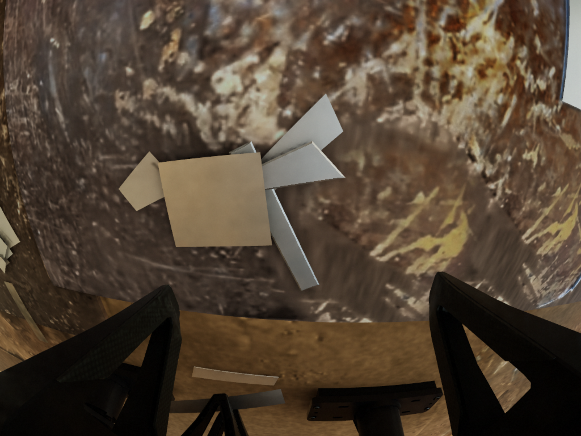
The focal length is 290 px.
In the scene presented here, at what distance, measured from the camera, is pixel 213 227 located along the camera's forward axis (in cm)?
21.5

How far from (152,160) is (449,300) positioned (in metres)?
0.198

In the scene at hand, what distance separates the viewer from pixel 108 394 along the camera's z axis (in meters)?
0.302

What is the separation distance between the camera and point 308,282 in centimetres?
24.4

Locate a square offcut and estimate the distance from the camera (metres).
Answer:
[231,181], 0.195 metres

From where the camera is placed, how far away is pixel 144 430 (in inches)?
2.68

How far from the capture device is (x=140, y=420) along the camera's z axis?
7.0cm

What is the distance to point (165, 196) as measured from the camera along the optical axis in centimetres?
20.4

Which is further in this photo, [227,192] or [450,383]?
[227,192]

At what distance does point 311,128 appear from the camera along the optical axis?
0.182 m

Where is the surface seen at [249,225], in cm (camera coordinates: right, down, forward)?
(-3.0, 0.5, 21.1)

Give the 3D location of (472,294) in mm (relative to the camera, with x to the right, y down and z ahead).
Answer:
(55, 23, 75)

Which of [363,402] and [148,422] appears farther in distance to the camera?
[363,402]

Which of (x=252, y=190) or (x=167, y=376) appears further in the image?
(x=252, y=190)

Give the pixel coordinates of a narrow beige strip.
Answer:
(21, 306)

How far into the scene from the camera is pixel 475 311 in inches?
2.66

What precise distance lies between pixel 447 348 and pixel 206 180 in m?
0.173

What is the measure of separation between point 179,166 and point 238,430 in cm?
22.3

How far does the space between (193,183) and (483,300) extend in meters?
0.183
